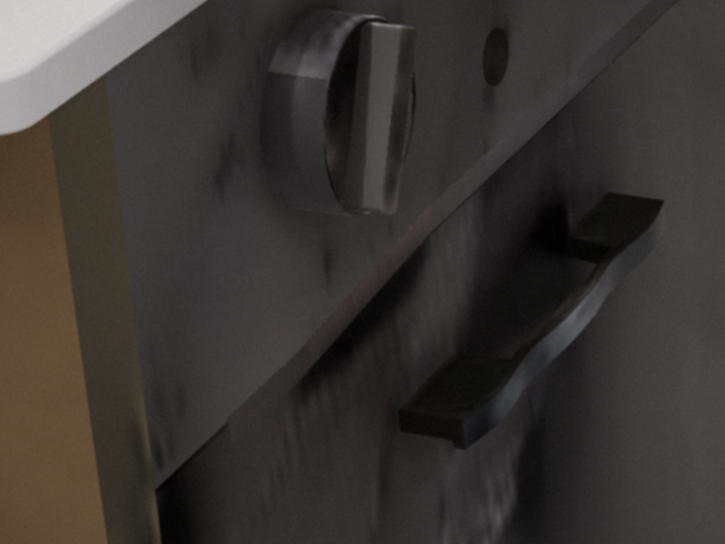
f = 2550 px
[request] Quick one: the spot at pixel [623, 139] nearer the lens than the stove knob seen at [333, 145]? Return a boolean.
[reply] false
[request] Need depth of the spot at pixel [492, 366] from the camera.
[reply] 626 mm
[request] Verify: the spot at pixel [313, 133] has smaller depth from the camera than the spot at pixel [630, 100]. Return a boolean.
[reply] true
[request] How far off is the spot at pixel [405, 320] from whoever took this picture?
[reply] 609 mm
[request] Is the spot at pixel [603, 184] or the spot at pixel [65, 516] the nearer one?
[reply] the spot at pixel [65, 516]
[request] Length of the straight line joining the stove knob seen at [333, 145] and the spot at pixel [603, 184]?
[reply] 181 mm
